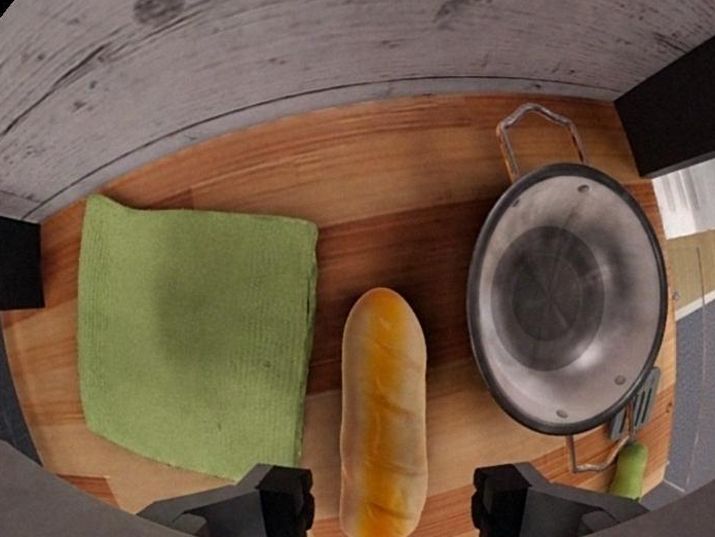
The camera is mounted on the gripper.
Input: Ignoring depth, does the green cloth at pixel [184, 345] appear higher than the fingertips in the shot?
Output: Yes.
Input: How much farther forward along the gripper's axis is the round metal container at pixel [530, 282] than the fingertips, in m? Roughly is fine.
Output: 0.04 metres.
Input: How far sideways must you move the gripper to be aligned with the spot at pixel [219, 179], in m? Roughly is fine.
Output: 0.07 metres left.
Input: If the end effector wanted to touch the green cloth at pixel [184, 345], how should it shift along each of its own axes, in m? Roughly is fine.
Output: 0.08 metres left, 0.04 metres up, 0.02 metres forward.
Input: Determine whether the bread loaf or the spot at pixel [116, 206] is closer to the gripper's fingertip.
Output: The bread loaf.
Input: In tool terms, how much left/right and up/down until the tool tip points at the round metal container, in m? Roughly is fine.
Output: 0.06 metres right, 0.06 metres up.
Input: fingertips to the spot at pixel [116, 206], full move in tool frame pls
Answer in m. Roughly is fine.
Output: 0.11 metres left, 0.09 metres up, 0.01 metres forward.
